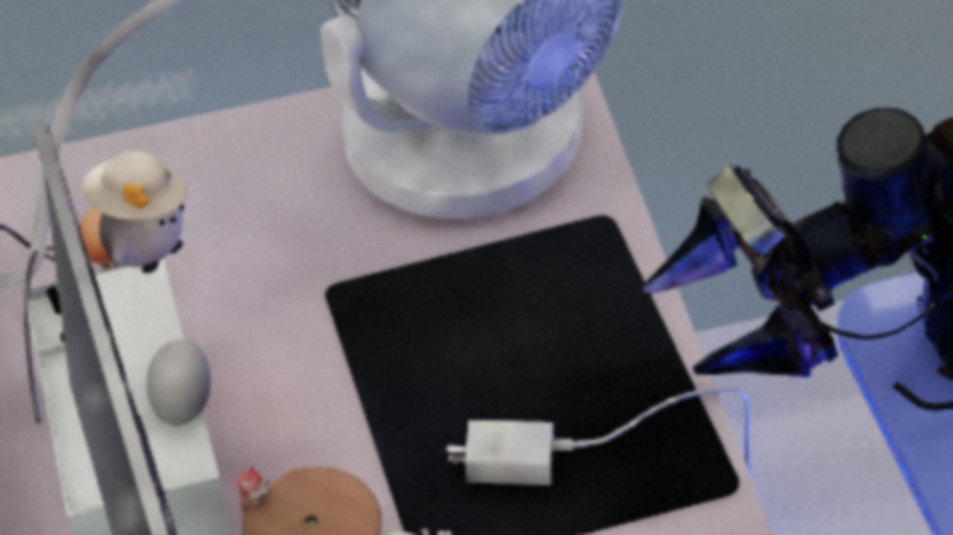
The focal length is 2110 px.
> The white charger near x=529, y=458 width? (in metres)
0.07 meters
